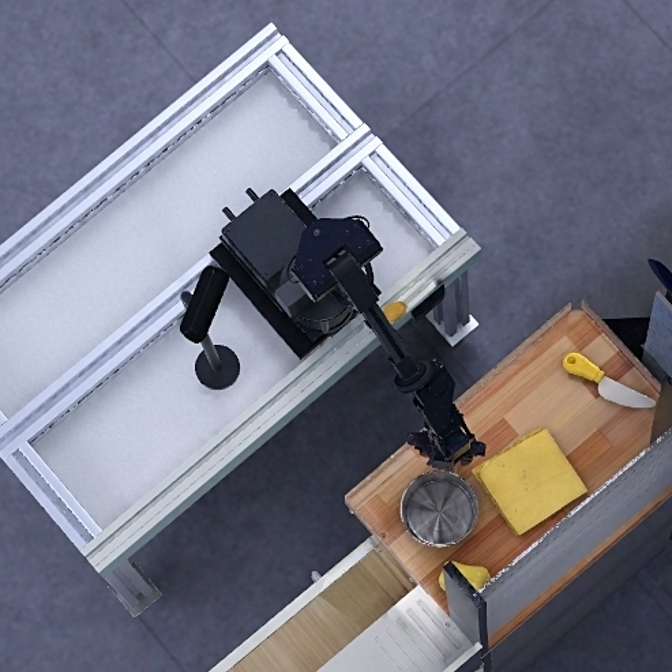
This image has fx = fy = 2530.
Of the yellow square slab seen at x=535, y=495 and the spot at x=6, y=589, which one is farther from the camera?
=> The spot at x=6, y=589
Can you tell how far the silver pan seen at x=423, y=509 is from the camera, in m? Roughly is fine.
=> About 3.3 m
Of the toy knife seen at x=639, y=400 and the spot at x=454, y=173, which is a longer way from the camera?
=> The spot at x=454, y=173
